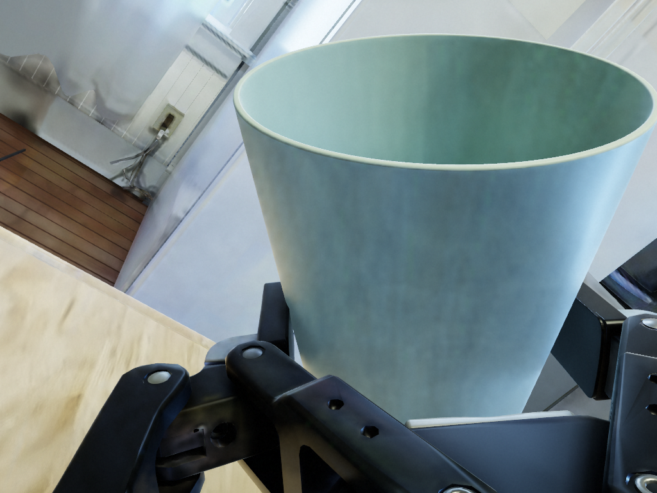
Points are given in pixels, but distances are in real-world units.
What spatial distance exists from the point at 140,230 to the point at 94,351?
63.04 inches

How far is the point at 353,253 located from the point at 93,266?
68.27 inches

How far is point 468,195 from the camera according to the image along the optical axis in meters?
0.090

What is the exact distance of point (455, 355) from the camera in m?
0.116

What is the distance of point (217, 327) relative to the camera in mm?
1418

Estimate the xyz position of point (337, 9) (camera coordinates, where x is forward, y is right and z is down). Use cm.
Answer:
(116.0, 1.8, -48.9)

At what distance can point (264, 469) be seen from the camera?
117mm

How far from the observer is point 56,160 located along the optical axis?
6.246ft

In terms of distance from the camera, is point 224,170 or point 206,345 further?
point 224,170

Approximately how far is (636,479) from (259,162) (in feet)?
0.264

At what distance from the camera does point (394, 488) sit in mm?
74

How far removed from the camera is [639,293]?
70.73 inches

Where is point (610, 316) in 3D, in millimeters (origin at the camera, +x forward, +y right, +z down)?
(130, 65, 16)

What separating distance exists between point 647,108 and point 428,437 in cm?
7.8

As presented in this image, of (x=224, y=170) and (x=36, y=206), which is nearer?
(x=224, y=170)

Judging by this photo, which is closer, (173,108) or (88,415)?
(88,415)

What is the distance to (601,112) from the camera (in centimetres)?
13.4
